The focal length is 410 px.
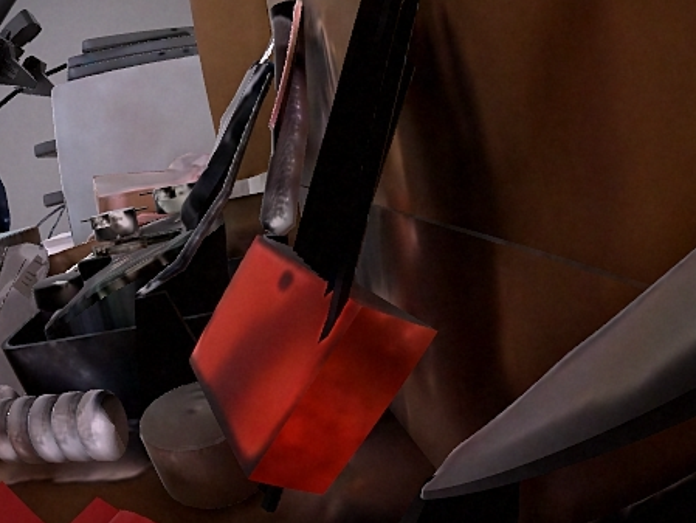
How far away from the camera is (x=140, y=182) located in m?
0.284

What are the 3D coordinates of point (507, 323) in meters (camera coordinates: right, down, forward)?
(0.031, 0.012, 0.077)

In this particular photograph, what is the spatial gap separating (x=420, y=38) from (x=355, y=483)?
5.16 inches

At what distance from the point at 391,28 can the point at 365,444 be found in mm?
133

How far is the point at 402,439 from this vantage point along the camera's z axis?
0.469 ft

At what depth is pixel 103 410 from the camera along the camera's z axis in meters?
0.132

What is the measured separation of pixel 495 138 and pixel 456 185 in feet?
0.062

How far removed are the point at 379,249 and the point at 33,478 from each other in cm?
17.1

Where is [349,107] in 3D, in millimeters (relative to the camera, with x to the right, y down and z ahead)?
(0, -32, 83)

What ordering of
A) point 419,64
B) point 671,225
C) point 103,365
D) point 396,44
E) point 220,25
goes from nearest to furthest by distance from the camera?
point 671,225 < point 396,44 < point 419,64 < point 103,365 < point 220,25

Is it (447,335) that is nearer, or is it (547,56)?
(547,56)

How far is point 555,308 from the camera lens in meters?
0.062

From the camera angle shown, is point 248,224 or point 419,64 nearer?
point 419,64

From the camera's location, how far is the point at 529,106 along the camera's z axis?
59 millimetres

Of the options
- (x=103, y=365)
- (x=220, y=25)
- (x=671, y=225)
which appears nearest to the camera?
(x=671, y=225)

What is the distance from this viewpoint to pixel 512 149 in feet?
0.220

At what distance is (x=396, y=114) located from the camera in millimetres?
72

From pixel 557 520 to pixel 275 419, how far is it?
0.201ft

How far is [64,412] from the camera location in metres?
0.126

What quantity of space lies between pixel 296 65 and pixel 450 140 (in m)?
0.093

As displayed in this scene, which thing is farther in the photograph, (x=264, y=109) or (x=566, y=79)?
(x=264, y=109)

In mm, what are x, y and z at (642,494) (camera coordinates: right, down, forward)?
(45, 36, 45)

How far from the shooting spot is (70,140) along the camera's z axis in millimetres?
333
